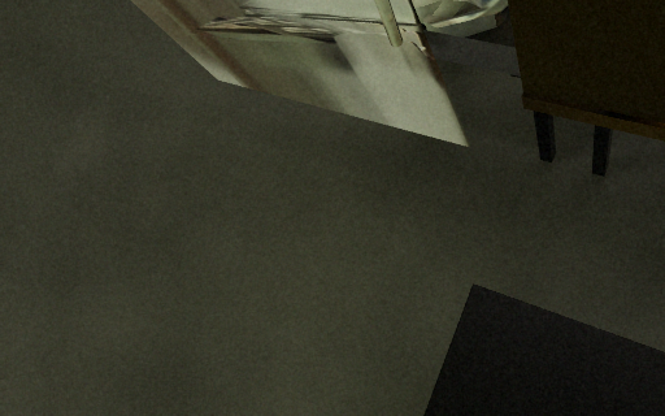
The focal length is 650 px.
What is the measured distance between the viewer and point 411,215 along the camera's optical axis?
198.2 centimetres

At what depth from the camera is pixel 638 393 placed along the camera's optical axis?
1002 millimetres

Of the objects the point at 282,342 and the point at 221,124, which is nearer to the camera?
the point at 282,342

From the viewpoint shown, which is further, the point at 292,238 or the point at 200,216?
the point at 200,216

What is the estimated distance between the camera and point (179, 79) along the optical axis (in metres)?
2.44

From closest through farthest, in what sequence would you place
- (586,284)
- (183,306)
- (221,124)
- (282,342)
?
1. (586,284)
2. (282,342)
3. (183,306)
4. (221,124)

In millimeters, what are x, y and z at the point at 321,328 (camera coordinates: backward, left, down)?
(-1980, 34, 366)

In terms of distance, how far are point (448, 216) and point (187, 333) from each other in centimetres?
92.9

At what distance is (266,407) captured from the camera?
196.9 cm

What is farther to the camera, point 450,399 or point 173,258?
point 173,258

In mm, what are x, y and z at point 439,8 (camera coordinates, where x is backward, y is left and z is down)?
(-1224, -202, -376)

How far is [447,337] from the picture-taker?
6.049 feet

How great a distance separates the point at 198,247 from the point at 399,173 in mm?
732

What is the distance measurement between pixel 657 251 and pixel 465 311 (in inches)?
34.18

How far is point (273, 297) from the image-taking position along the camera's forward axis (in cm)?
206.4

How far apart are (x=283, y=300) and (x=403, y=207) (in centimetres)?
47.7

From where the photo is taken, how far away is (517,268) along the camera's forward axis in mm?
1830

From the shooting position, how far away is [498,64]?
1.20 meters

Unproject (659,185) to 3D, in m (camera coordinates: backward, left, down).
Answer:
(-1.764, -0.887, -0.062)

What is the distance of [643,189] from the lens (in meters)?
1.77

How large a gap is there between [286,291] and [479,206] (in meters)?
0.66

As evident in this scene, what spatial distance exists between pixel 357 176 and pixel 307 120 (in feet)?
0.94

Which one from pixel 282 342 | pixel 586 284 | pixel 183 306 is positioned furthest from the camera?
pixel 183 306
